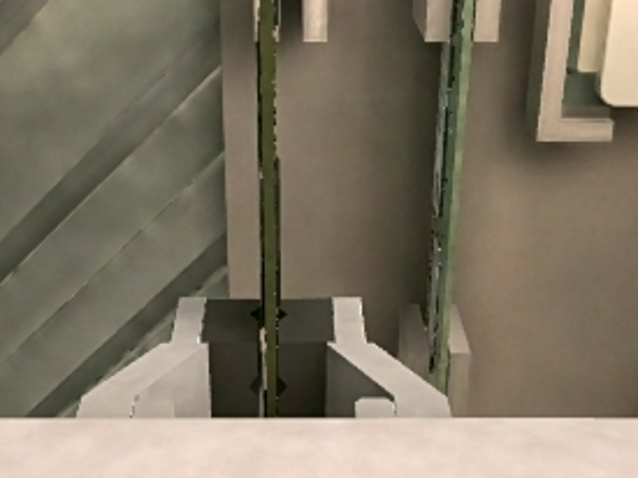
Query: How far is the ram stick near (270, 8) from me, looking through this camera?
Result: Approx. 13.5 cm
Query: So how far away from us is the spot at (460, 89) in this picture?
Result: Approx. 21.0 cm
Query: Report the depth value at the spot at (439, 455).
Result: Approx. 12.4 cm
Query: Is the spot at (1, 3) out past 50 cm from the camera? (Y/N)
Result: N
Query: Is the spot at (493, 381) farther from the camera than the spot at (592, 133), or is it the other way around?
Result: The spot at (493, 381)
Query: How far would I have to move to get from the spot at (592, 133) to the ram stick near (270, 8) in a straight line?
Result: Approx. 12.0 cm
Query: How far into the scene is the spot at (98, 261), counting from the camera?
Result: Approx. 26.6 cm
